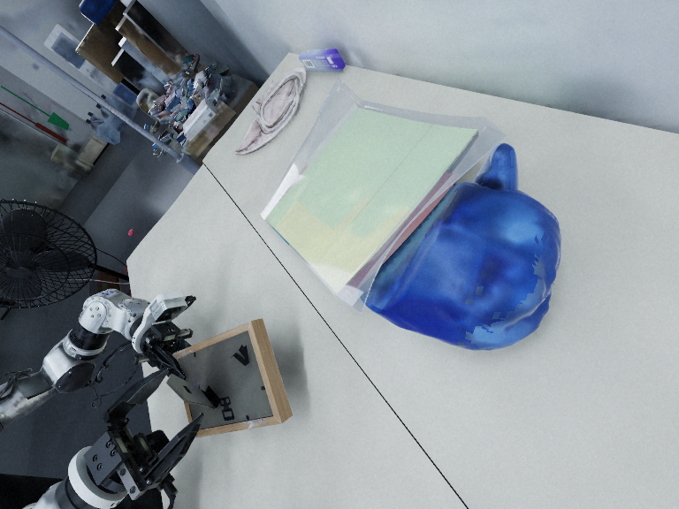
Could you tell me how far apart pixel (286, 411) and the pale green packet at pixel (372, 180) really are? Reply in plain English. Around 0.321 meters, point to point.
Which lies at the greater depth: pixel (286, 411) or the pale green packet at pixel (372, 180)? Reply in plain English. The pale green packet at pixel (372, 180) is more distant.
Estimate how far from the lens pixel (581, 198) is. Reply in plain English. 0.371 meters.
